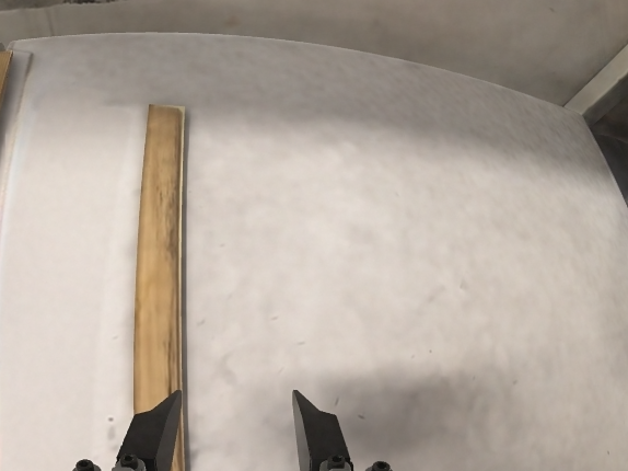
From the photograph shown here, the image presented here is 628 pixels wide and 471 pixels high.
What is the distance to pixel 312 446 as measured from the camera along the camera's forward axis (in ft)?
0.414

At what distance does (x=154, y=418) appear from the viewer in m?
0.134

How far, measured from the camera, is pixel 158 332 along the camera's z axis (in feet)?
0.852

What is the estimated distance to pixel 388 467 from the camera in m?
0.111

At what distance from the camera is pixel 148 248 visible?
283 mm

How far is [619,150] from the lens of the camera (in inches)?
30.25

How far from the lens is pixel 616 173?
0.710 m

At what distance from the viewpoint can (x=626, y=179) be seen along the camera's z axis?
2.353ft
